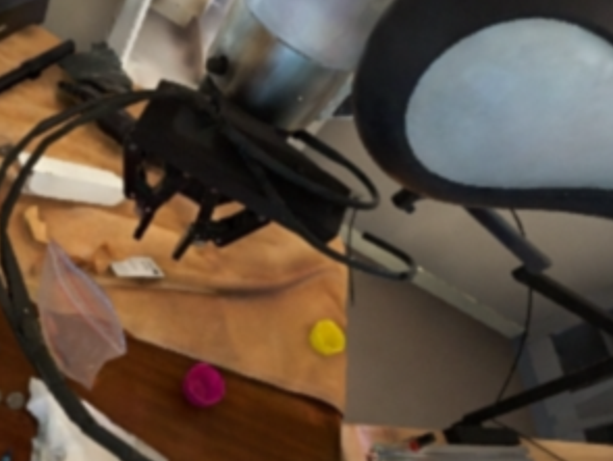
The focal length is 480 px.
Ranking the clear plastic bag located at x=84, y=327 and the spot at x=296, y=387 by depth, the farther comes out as the spot at x=296, y=387.
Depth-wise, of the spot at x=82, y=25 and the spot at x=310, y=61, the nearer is the spot at x=310, y=61.
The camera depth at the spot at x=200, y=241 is seventeen inches.
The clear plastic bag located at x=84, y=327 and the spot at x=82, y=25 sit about seventy-five inches from each other.
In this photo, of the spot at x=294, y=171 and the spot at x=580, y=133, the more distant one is the spot at x=294, y=171.
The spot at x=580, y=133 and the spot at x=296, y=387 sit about twenty-six inches from each other.
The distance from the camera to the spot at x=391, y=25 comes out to eight inches.
